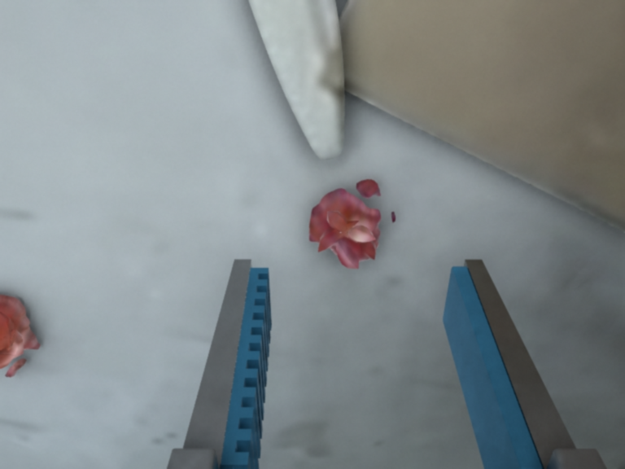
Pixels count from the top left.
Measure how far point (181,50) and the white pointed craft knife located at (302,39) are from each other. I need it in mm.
Roughly 30 mm.
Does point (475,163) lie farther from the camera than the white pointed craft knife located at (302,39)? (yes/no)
Yes.
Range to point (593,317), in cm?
Roughly 17.1 cm.
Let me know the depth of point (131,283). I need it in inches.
Roughly 6.5 in.
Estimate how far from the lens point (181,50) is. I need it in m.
Roughly 0.127 m.
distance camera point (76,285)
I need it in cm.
Roughly 16.5 cm.
